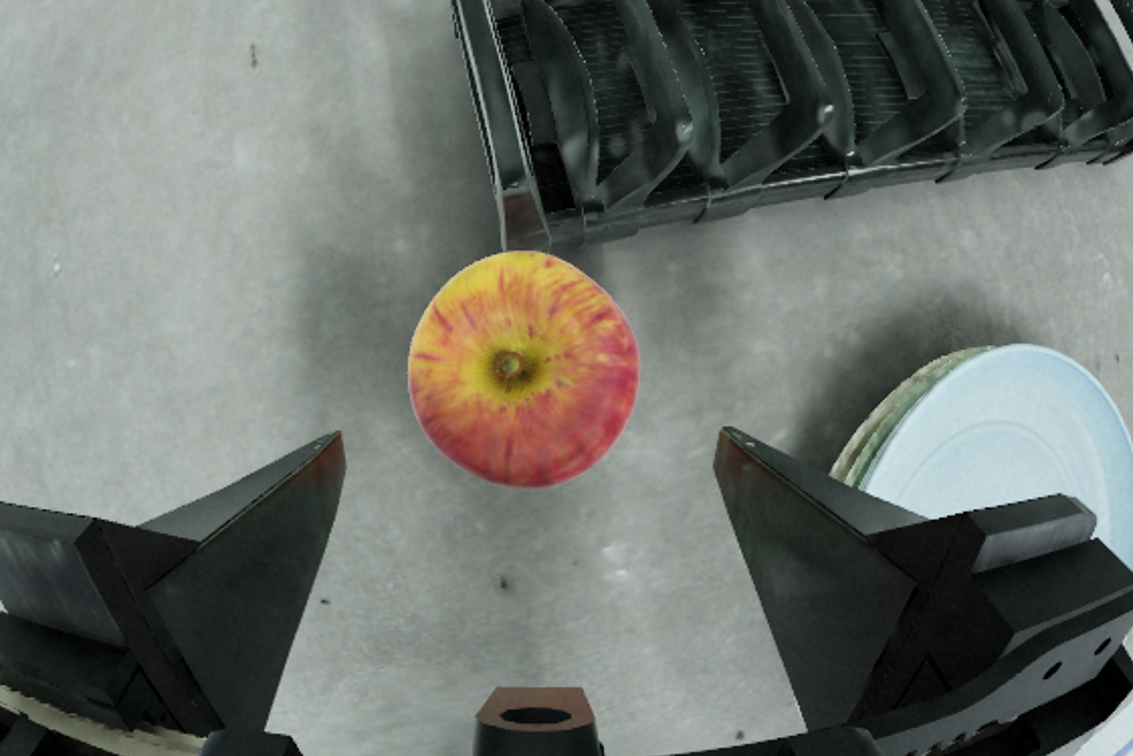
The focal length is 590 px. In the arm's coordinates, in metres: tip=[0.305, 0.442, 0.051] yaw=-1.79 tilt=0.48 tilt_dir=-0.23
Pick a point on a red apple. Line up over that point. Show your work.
Red apple: pixel (560, 374)
Where the gripper would land: (529, 449)
Error right in the image ≈ 0.008 m
Error up in the image ≈ 0.019 m
Image right, in the arm's axes = (cos(yaw), sin(yaw)) = (cos(-1.79), sin(-1.79)) = (-0.217, -0.976)
Image up, in the arm's axes = (-sin(yaw), cos(yaw)) = (0.976, -0.217)
Move = error right * image right + error up * image up = 0.008 * (-0.217, -0.976) + 0.019 * (0.976, -0.217) = (0.017, -0.012) m
Target = tip + move = (0.305, 0.442) + (0.017, -0.012) = (0.322, 0.430) m
Length of the move = sqrt(0.017^2 + (-0.012)^2) = 0.021 m
Lined up to begin with (within 0.02 m)? 0.021 >= 0.02, so no
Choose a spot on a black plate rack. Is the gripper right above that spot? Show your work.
Black plate rack: pixel (616, 132)
Where the gripper would land: (529, 449)
Error right in the image ≈ 0.035 m
Error up in the image ≈ 0.115 m
Image right, in the arm's axes = (cos(yaw), sin(yaw)) = (cos(-1.79), sin(-1.79)) = (-0.217, -0.976)
Image up, in the arm's axes = (-sin(yaw), cos(yaw)) = (0.976, -0.217)
Move = error right * image right + error up * image up = 0.035 * (-0.217, -0.976) + 0.115 * (0.976, -0.217) = (0.105, -0.059) m
Target = tip + move = (0.305, 0.442) + (0.105, -0.059) = (0.410, 0.383) m
Length of the move = sqrt(0.105^2 + (-0.059)^2) = 0.120 m
Lined up (within 0.02 m)? 0.120 >= 0.02, so no
